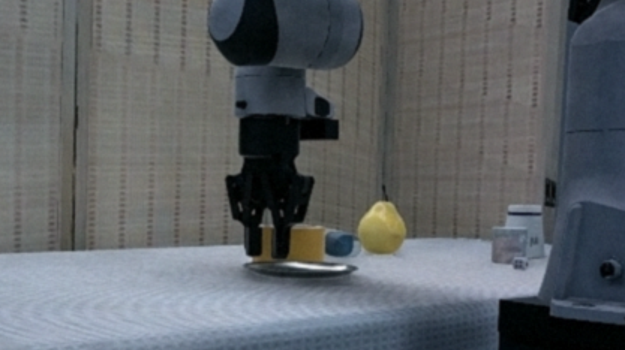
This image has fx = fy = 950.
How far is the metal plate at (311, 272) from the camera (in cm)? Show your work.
Real span ~ 12.5 cm
Edge pixels: (249, 269), (356, 269)
Span in pixels = 356 - 249 = 107 px
Depth = focal length * real span / span in pixels = 950 * 12.5 / 107 = 111.0 cm
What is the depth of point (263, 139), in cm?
113.5
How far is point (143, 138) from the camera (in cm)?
167.6
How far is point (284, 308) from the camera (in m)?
0.855
